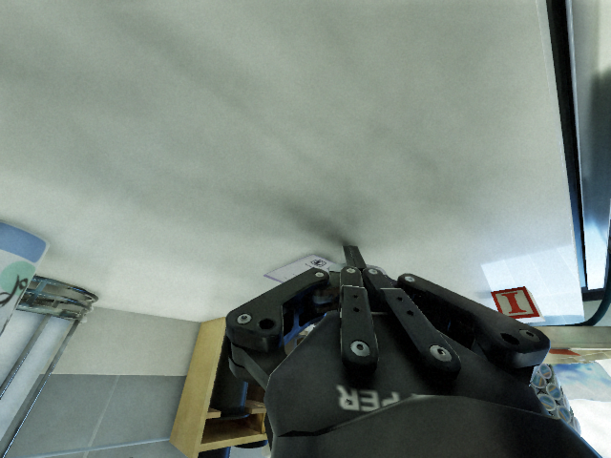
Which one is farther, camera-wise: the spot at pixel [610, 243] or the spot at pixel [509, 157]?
the spot at pixel [610, 243]
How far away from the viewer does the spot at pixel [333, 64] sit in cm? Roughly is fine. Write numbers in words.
seven centimetres
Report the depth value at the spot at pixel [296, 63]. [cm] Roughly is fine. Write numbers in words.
seven centimetres
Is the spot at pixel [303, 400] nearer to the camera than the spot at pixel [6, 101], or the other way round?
the spot at pixel [303, 400]
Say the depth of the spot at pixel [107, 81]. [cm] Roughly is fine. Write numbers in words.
seven centimetres
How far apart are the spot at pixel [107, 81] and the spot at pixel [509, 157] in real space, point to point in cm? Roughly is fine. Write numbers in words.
sixteen centimetres
